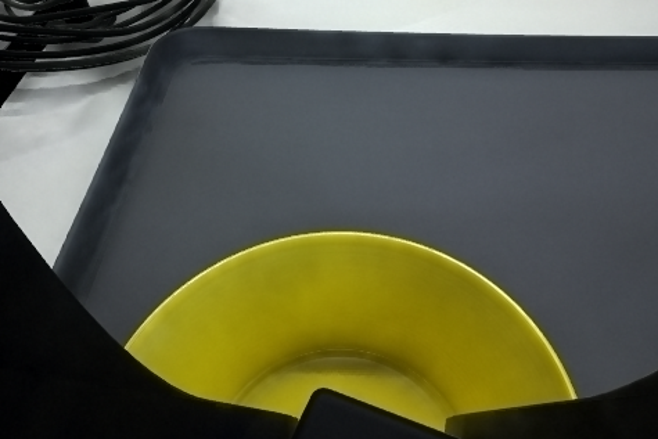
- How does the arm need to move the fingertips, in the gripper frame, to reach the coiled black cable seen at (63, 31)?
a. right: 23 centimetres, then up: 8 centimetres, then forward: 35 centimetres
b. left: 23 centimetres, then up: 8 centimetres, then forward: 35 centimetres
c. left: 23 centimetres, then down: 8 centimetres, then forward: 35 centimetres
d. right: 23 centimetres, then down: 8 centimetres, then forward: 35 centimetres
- b.
